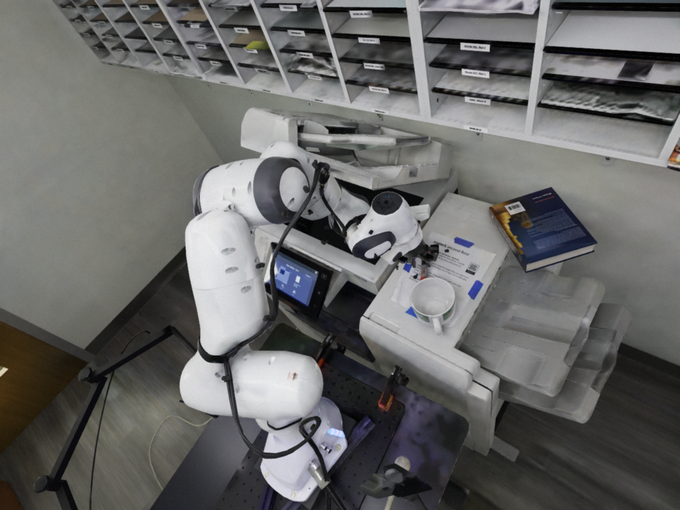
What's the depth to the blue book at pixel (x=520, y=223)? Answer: 115 cm
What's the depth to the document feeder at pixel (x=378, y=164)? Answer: 135 cm
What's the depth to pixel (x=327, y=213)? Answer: 78 cm
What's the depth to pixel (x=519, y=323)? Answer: 109 cm
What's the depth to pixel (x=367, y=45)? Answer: 103 cm
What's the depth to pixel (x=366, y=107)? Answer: 110 cm
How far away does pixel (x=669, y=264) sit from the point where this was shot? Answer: 127 cm
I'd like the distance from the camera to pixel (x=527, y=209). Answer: 117 cm
